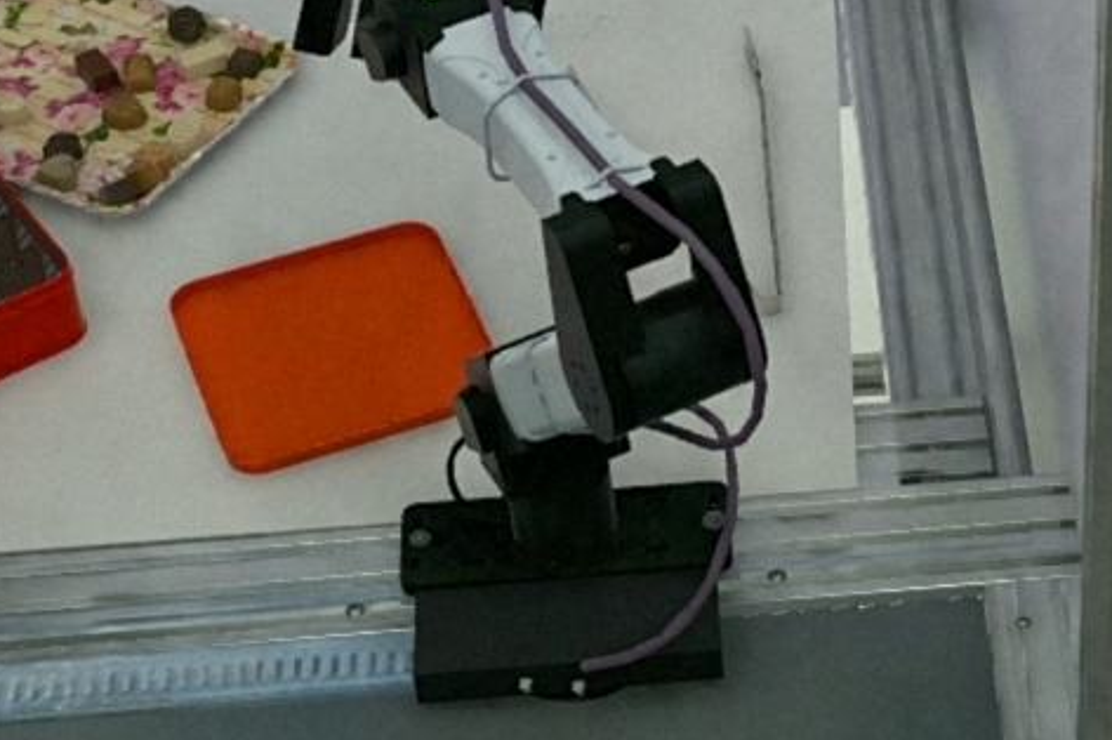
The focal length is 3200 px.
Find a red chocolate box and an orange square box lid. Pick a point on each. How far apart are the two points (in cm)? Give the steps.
Red chocolate box: at (10, 349), depth ≈ 210.2 cm
Orange square box lid: at (286, 385), depth ≈ 210.4 cm
Gap across the image ≈ 18.2 cm
Depth gap = 210.4 − 210.2 = 0.2 cm
Distance = √(gap across the image² + depth gap²) = √(18.2² + 0.2²) = 18.2 cm
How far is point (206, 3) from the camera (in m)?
2.42
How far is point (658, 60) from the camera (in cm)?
236.7
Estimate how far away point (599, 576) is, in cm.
194.3
